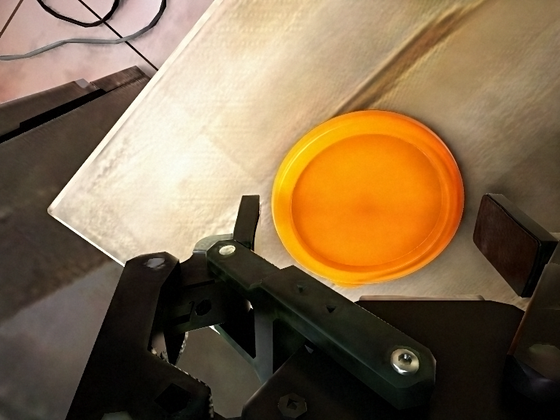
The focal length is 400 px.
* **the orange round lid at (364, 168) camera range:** 0.165 m
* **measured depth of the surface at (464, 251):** 0.185 m
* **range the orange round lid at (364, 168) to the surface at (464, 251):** 0.065 m
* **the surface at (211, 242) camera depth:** 0.126 m
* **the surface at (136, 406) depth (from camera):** 0.068 m
